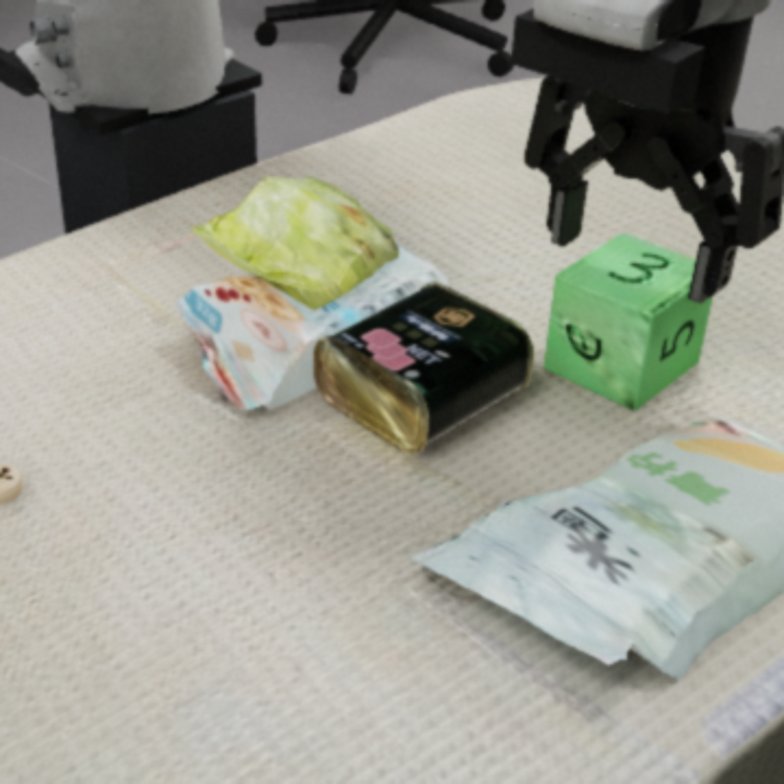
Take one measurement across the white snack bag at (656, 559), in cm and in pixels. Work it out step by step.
Physical size ≈ 10.8 cm
Opposite edges: (604, 470), (707, 647)
Apparent size = √((707 - 604)² + (647 - 470)²) = 205 px
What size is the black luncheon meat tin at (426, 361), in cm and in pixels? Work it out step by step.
Physical size ≈ 11.1 cm
Opposite edges: (342, 412), (503, 315)
Apparent size = √((503 - 342)² + (412 - 315)²) = 188 px
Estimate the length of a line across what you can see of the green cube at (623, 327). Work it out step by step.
Physical size ≈ 9.8 cm
Opposite edges: (598, 394), (655, 244)
Apparent size = √((655 - 598)² + (394 - 244)²) = 160 px
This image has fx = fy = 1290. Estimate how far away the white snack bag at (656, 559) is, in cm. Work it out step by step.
Distance = focal length · physical size / apparent size = 1290 · 10.8 / 205 = 68.0 cm
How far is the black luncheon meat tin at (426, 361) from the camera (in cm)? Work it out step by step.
Distance = focal length · physical size / apparent size = 1290 · 11.1 / 188 = 76.2 cm
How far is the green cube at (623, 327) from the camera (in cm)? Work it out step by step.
Distance = focal length · physical size / apparent size = 1290 · 9.8 / 160 = 79.0 cm
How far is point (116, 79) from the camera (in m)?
1.120
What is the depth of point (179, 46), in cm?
111.5
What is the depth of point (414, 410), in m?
0.719
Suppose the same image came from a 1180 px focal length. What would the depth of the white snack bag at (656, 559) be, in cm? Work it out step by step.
Distance = focal length · physical size / apparent size = 1180 · 10.8 / 205 = 62.2 cm
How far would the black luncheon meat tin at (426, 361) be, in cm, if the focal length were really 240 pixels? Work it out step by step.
Distance = focal length · physical size / apparent size = 240 · 11.1 / 188 = 14.2 cm
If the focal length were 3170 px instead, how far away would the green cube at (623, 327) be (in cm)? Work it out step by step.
Distance = focal length · physical size / apparent size = 3170 · 9.8 / 160 = 194.2 cm
